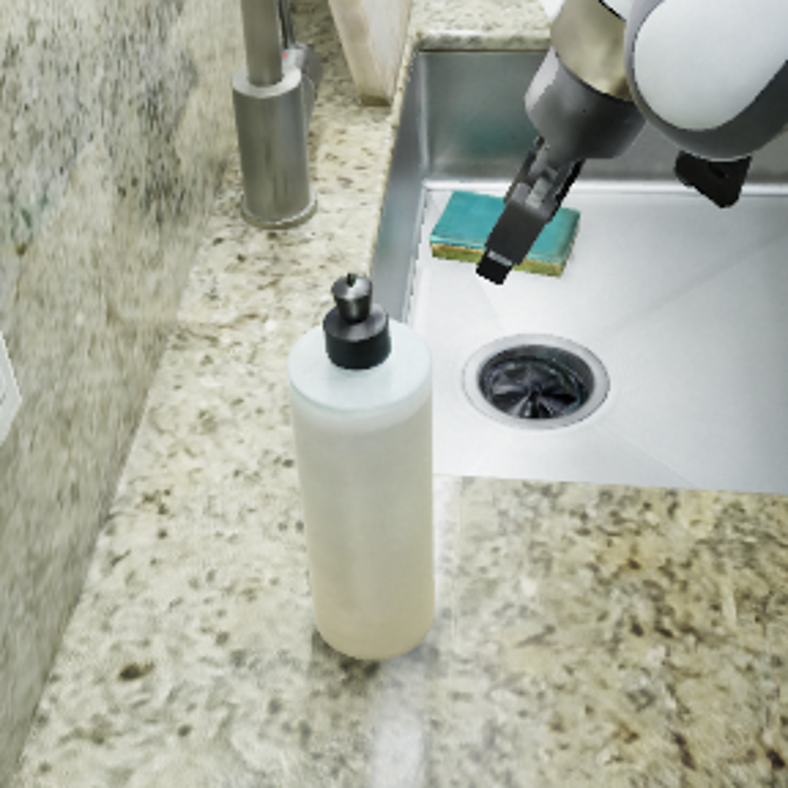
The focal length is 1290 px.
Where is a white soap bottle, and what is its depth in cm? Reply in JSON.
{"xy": [351, 428], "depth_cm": 53.2}
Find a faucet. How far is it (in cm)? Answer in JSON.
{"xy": [261, 31], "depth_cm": 83.5}
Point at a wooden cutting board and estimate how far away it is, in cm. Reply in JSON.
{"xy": [381, 42], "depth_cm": 102.2}
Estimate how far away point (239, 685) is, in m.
0.639
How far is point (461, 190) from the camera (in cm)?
117.9
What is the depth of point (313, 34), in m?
1.134
